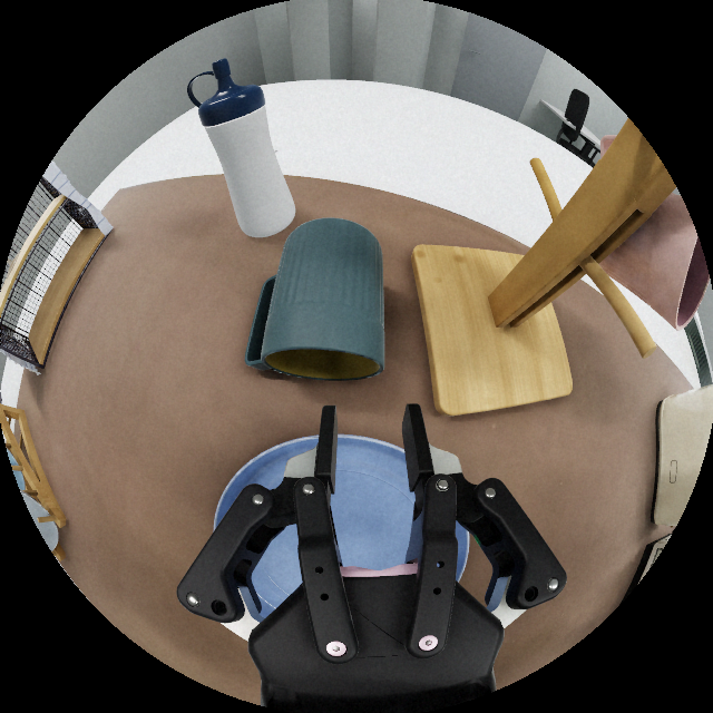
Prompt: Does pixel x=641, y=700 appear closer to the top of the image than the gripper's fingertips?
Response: No.

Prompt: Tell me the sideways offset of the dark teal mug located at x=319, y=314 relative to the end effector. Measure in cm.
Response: Should be 2.7 cm to the left.

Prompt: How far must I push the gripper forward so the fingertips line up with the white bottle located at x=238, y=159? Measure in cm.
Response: 14.5 cm from the fingertips.

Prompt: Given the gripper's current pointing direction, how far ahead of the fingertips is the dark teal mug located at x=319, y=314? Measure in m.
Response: Around 0.037 m forward.

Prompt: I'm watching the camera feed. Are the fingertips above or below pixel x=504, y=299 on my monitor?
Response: In the photo, the fingertips are below pixel x=504, y=299.

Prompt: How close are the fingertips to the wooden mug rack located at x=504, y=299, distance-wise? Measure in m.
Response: It measures 0.154 m.

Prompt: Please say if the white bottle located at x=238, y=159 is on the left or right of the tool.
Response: Left, that's it.

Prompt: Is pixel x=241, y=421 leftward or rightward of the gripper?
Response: Left!

